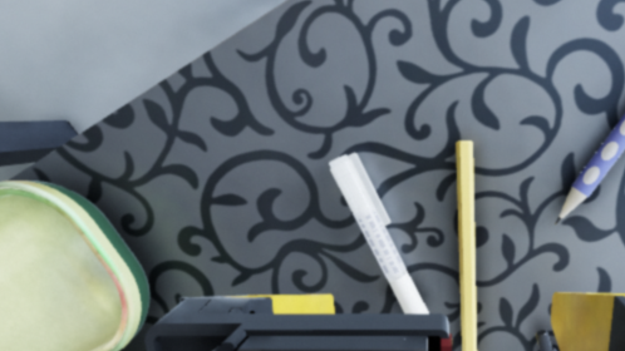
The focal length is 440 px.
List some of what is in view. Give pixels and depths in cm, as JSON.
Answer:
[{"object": "slim white cylinder", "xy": [357, 194], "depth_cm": 21.5}, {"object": "yellow pencil", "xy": [466, 186], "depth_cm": 19.9}]

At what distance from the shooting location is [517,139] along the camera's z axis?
7.67 inches

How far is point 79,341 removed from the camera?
0.962 feet

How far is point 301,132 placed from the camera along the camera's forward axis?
0.23 m

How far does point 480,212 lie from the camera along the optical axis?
206 millimetres

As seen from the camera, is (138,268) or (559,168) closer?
(559,168)

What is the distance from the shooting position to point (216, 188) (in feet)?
0.83

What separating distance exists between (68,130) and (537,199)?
75.2 cm

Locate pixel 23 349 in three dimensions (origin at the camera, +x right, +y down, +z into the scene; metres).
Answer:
(-0.159, 0.106, 0.308)

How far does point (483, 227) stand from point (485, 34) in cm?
9.2

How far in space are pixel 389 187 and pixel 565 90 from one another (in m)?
0.10

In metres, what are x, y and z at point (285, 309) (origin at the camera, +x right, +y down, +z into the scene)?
(-0.006, 0.042, 0.140)

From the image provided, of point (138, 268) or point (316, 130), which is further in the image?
point (138, 268)

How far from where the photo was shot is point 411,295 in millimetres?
213

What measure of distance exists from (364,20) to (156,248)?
0.17 m

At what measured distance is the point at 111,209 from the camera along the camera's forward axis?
27.5 centimetres

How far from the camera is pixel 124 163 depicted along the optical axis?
26.8 centimetres
